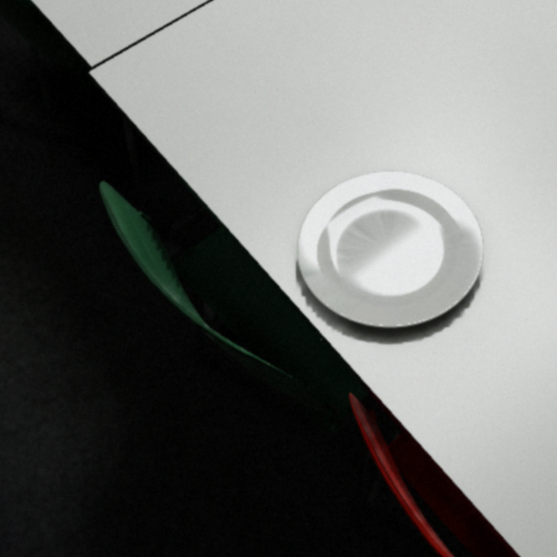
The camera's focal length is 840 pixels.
Is the white plate at (408, 265) out past 620 mm from the camera? True or false? -> true
Depth check: which is nearer the camera, point (439, 107) or point (399, 327)? -> point (399, 327)
Quick one: depth of point (509, 275)? -> 1159 mm
How far from the camera would you say point (147, 118) is? -> 1386 mm
depth of point (545, 323) -> 1114 mm
Where along the depth axis is point (453, 240), counting from the camera? -> 1184 mm
Tell me if point (494, 215) is nearer to the camera than 780 mm. True or false? -> false
